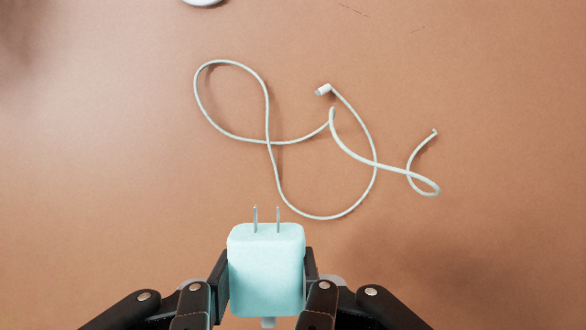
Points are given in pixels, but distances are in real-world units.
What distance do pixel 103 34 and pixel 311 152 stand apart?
25.0cm

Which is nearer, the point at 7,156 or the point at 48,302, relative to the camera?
the point at 7,156

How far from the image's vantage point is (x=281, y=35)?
0.276 metres

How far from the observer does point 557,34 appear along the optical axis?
28.6 centimetres

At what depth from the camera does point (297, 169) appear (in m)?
0.300

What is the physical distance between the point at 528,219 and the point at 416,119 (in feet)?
0.633

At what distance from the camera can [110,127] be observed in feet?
0.936

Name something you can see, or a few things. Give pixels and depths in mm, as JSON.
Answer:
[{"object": "white charger cable", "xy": [328, 88], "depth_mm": 272}, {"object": "light teal phone charger", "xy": [277, 271], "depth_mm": 136}]

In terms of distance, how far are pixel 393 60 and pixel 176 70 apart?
0.234 meters

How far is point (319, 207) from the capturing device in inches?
12.16

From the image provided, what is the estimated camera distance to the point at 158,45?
27.3cm

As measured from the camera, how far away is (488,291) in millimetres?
336

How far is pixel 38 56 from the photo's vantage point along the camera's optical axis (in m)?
0.271

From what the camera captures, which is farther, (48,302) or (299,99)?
(48,302)

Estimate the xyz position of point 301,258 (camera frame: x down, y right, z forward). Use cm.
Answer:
(5.0, 0.5, 13.8)

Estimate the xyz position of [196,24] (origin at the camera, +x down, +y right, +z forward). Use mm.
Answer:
(-146, -100, 271)

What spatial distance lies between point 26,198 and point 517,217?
1.897 feet
